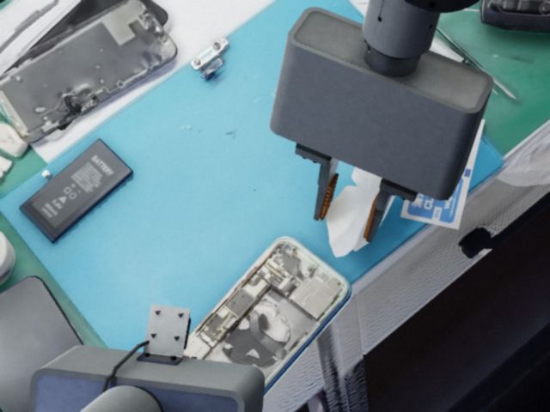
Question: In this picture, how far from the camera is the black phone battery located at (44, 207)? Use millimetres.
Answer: About 1185mm

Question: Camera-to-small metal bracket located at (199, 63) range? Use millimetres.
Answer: About 1225mm

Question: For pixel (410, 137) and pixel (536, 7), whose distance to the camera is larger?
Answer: Pixel (536, 7)

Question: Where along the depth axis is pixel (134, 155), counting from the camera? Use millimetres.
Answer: About 1202mm

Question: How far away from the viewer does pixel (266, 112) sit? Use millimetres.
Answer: About 1208mm

